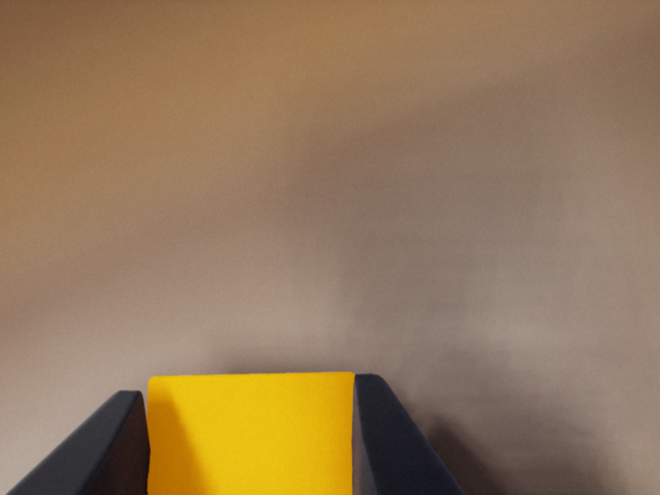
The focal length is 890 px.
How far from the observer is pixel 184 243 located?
0.154m

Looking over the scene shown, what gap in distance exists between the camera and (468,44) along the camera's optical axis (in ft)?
0.544

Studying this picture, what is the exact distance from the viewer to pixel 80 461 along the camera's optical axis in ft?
0.274

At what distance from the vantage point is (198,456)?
4.24 inches

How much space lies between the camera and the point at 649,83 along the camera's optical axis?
162mm

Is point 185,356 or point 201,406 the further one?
point 185,356

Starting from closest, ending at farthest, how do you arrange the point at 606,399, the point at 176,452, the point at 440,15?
the point at 176,452
the point at 606,399
the point at 440,15

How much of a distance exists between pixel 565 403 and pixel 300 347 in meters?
0.043

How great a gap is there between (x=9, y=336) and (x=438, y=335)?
72mm

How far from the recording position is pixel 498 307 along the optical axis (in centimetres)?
14.8

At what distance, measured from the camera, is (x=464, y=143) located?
159 millimetres

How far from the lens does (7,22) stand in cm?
17.2

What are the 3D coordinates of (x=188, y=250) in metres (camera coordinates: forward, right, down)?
(0.154, -0.024, 0.000)

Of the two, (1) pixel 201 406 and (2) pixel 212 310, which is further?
(2) pixel 212 310

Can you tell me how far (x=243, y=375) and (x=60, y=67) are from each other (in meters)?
0.086

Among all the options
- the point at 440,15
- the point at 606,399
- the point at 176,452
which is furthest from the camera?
the point at 440,15

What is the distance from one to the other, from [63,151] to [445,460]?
86 mm

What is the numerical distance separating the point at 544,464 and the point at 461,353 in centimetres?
2.1

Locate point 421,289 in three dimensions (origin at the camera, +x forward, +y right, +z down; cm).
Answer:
(15.0, 1.5, 0.7)

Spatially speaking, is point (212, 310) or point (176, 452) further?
point (212, 310)

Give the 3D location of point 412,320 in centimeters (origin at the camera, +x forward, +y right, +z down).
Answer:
(14.8, 1.4, 1.2)

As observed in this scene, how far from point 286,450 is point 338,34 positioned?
0.089m

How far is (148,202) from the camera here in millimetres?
157
